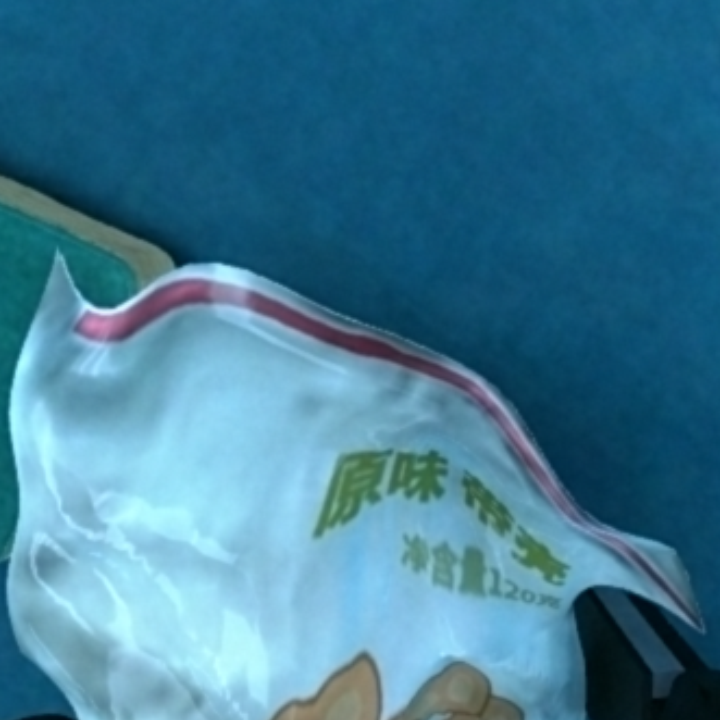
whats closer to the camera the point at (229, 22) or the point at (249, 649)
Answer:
The point at (249, 649)
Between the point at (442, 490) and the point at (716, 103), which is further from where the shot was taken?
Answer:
The point at (716, 103)
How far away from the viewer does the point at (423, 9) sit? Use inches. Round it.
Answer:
Approx. 7 inches
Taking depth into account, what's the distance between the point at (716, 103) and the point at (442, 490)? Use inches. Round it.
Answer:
Approx. 5 inches
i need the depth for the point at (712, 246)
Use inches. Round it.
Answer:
Approx. 7 inches
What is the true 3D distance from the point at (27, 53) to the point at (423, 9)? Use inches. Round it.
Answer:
Approx. 3 inches
